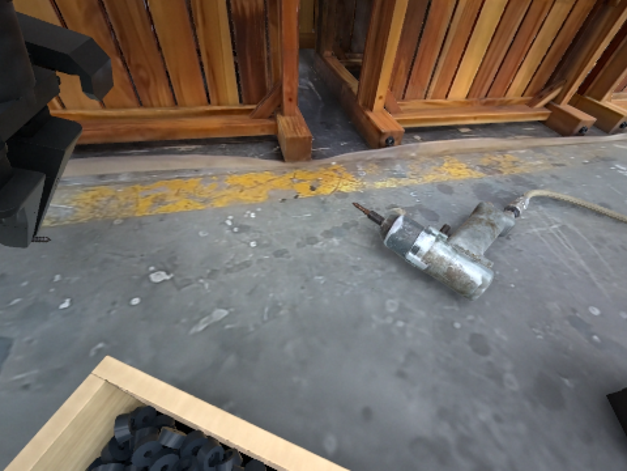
- How do the grey air drill at (x=438, y=255) and the light wooden parts box at (x=60, y=440) compare, which is closer to the camera?
= light wooden parts box
- How far from the camera would you say pixel (x=606, y=263) is in m?
= 0.352
- Any idea how far pixel (x=318, y=380) is from the light wooden parts box at (x=60, y=440) in m?
= 0.164
- How much further from the camera does pixel (x=547, y=80) appear to be than pixel (x=318, y=380) in m?
= 0.364
- Say which is more distant from the camera: pixel (x=466, y=463) or pixel (x=311, y=306).
= pixel (x=311, y=306)
- So how far away from us is pixel (x=376, y=315) in this picture in m?
= 0.286
- How far is pixel (x=197, y=119) from me, looking through this camera in m?
= 0.468
- What's the as-the-crow-flies distance from pixel (x=197, y=119) to the grey air drill at (x=438, y=255) in m?
= 0.424
